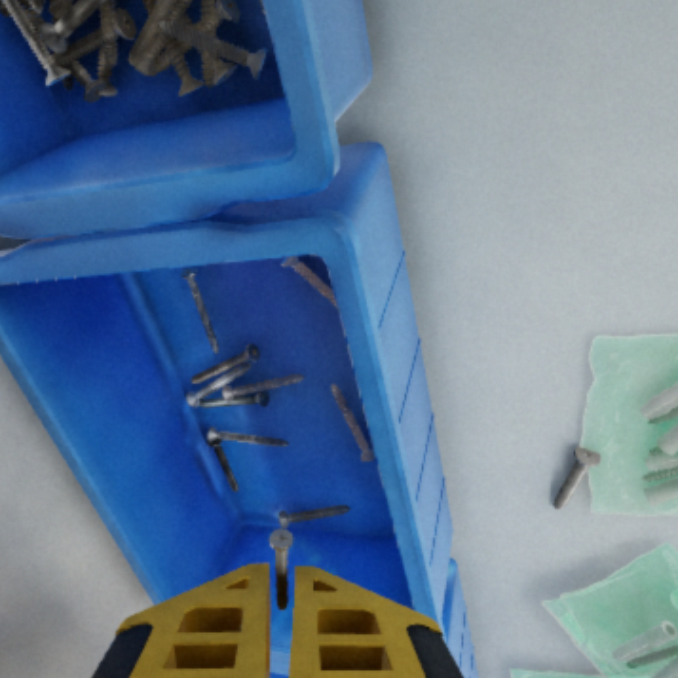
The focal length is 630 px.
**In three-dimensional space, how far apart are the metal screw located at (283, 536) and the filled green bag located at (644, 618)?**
144 millimeters.

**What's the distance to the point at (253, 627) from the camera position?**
105 millimeters.

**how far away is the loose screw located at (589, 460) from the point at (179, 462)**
131 millimeters.

